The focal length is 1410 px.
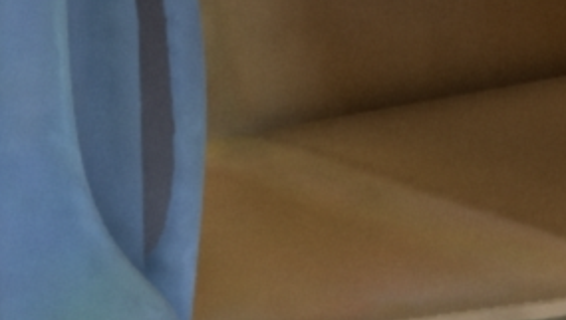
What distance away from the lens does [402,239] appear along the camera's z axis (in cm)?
18.3

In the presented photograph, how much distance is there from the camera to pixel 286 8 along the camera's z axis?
0.759 feet

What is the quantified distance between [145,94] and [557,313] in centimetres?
6.6

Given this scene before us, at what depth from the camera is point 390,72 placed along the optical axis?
9.14 inches

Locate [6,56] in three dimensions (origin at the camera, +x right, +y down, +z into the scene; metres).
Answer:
(-0.021, -0.008, 0.106)

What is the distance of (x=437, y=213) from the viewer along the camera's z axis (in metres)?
0.188

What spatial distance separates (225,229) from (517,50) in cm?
5.9

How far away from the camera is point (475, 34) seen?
0.748 feet

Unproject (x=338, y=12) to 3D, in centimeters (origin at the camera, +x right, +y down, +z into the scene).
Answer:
(0.9, -2.4, 23.0)

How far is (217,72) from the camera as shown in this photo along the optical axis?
0.237 metres

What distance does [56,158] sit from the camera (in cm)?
10.4

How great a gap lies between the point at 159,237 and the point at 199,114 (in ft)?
0.036

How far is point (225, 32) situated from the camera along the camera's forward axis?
234mm
